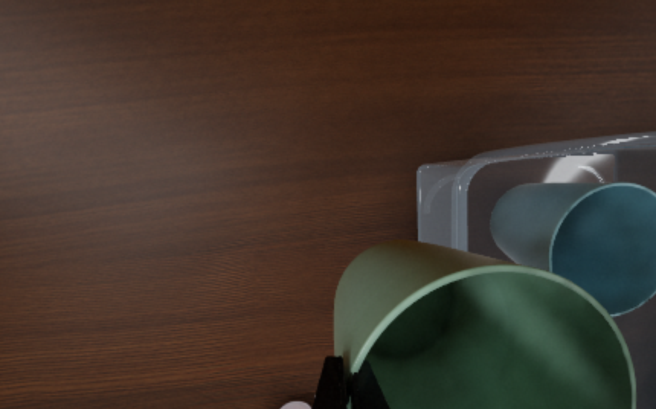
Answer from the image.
I need to know which is nearer the camera, pixel x=225, y=167 or pixel x=545, y=313.
Pixel x=545, y=313.
Guess how far pixel x=255, y=147 is from the lens. Round it.
0.27 meters.
Work out which of pixel x=440, y=305 and pixel x=2, y=338 is closer to the camera.
Pixel x=440, y=305.
How far from the camera would you say pixel x=308, y=266 is? Round it.
0.29 meters.
distance camera pixel x=514, y=6
Round it.
0.28 meters.
Pixel x=255, y=147 is how far from pixel x=2, y=338? Round it.
0.22 meters.
distance from pixel x=514, y=6 to pixel x=440, y=305? Round it.
0.22 meters.
